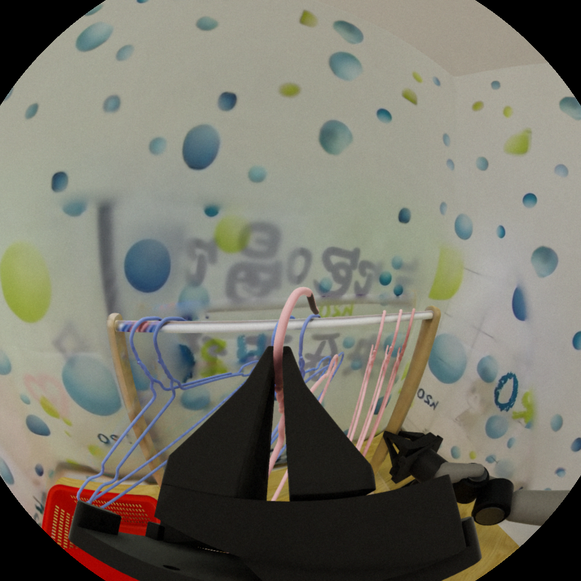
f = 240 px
The camera sees the pink hanger at pixel x=280, y=345 at a depth of 10.0 cm.
The camera sees the clothes rack at pixel x=424, y=341 at a depth of 32.1 cm.
The camera sees the blue hanger at pixel x=153, y=380 at a depth of 22.9 cm.
The camera sees point x=148, y=376 at a depth of 22.4 cm.
The camera sees point x=260, y=396 at a depth of 7.1 cm.
